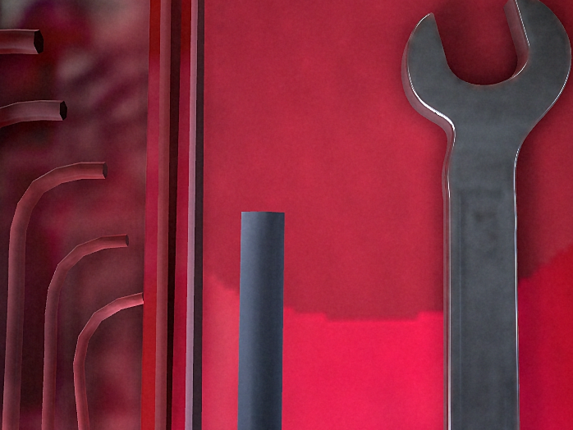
Going straight from the long dark bar at pixel (254, 229) to the spot at (552, 45) covers 10.0 cm.
Comparing how far the silver wrench at pixel (480, 363) and the long dark bar at pixel (254, 229) are from the camera, the nearer is the long dark bar.
A straight line from the silver wrench at pixel (480, 363) to the spot at (182, 376) would be 6.7 cm long.
